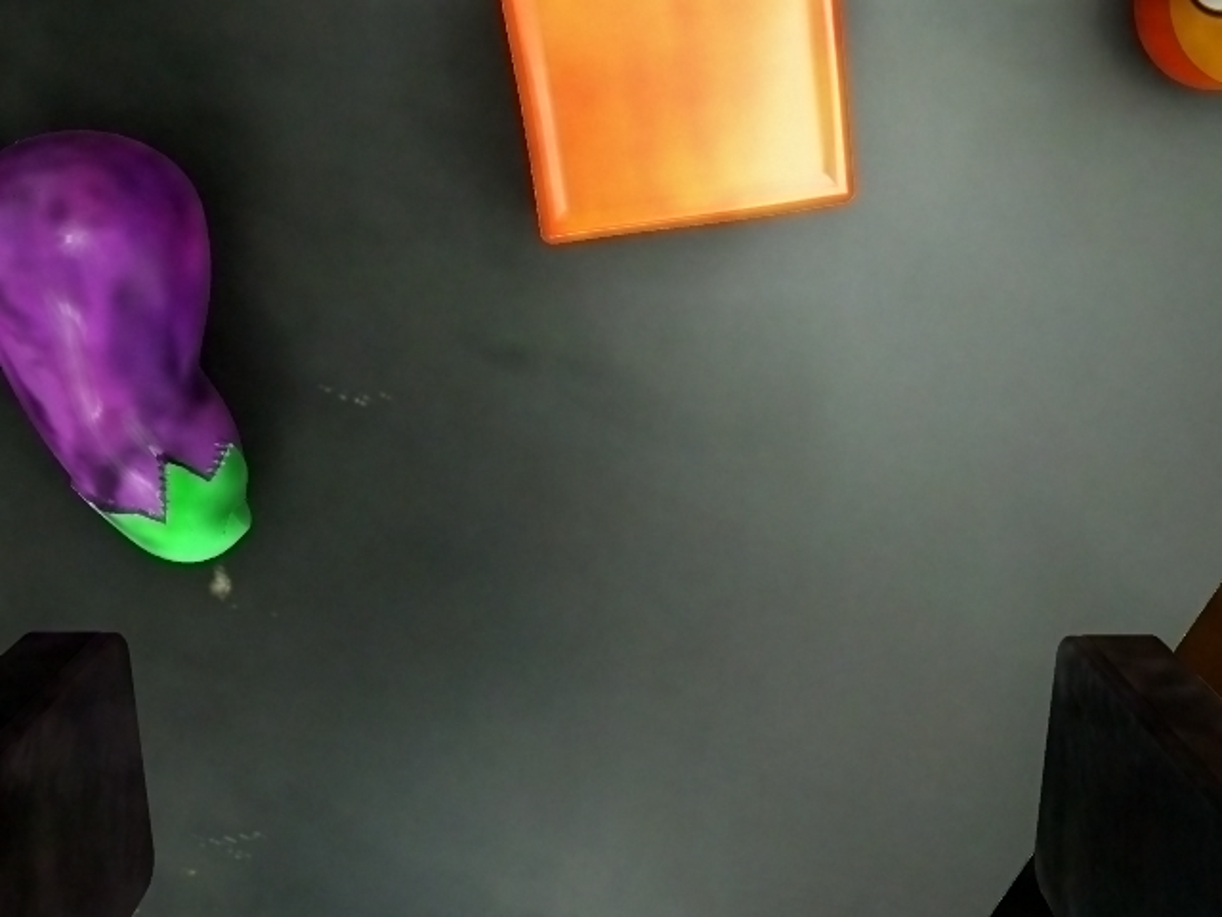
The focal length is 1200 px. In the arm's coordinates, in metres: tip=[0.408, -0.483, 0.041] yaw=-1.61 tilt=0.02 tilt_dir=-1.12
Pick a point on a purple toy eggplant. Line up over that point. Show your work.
Purple toy eggplant: at (113, 369)
Where the gripper would land: (593, 372)
Gap right in the picture ≈ -0.078 m
Gap up in the picture ≈ 0.007 m
Picture right, in the arm's axes = (cos(yaw), sin(yaw)) = (cos(-1.61), sin(-1.61)) = (-0.039, -0.999)
Picture up, in the arm's axes = (-sin(yaw), cos(yaw)) = (0.999, -0.039)
Move = gap right × picture right + gap up × picture up = -0.078 × (-0.039, -0.999) + 0.007 × (0.999, -0.039) = (0.010, 0.078) m
New position = tip + move = (0.408, -0.483) + (0.010, 0.078) = (0.418, -0.405) m
Distance to move = √(0.010² + 0.078²) = 0.079 m
Lined up already (within 0.02 m)? 0.079 ≥ 0.02, so no
